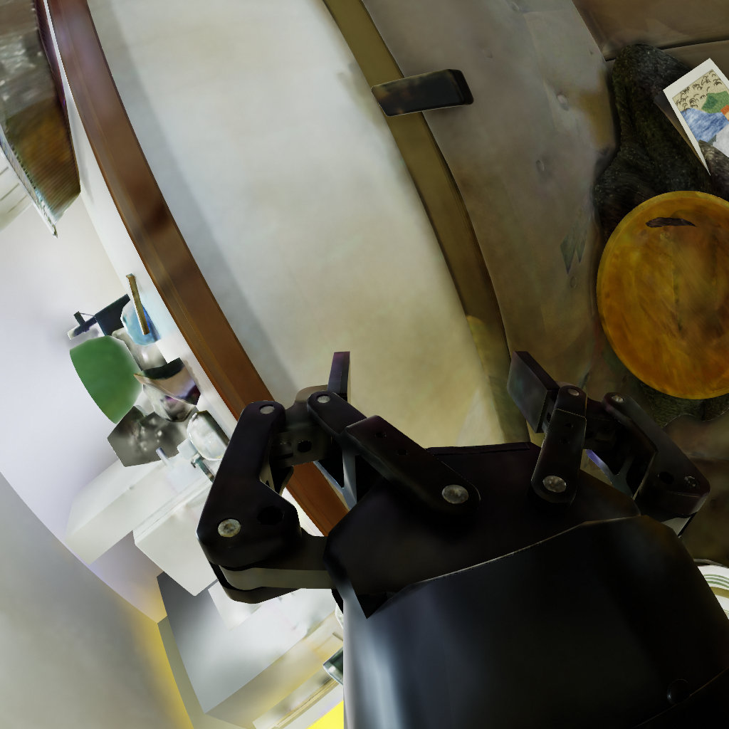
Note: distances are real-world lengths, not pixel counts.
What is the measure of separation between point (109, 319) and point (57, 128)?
3.433ft

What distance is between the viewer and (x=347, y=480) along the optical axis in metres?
0.11

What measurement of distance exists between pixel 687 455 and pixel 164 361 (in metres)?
1.38

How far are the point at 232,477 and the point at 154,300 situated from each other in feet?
0.85

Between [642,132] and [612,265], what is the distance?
21.3 cm

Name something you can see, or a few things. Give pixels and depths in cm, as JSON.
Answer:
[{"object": "black block", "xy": [421, 87], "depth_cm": 29.8}, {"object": "book", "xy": [672, 101], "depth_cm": 25.3}]

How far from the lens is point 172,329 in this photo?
280 millimetres

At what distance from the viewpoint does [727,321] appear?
347 millimetres

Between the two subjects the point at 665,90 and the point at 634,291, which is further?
the point at 634,291

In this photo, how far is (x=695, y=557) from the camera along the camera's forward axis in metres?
0.41

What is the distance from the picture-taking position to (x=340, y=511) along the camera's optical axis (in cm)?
34.5

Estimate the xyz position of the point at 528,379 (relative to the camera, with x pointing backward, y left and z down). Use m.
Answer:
(-0.144, -0.070, 0.006)

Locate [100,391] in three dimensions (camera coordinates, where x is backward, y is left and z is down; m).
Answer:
(-0.779, 0.692, 0.072)

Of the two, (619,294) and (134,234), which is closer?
(134,234)

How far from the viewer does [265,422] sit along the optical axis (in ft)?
0.35

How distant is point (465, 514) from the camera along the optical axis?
0.07m

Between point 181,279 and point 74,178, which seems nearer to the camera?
point 181,279

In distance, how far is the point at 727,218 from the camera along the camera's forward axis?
0.27 m
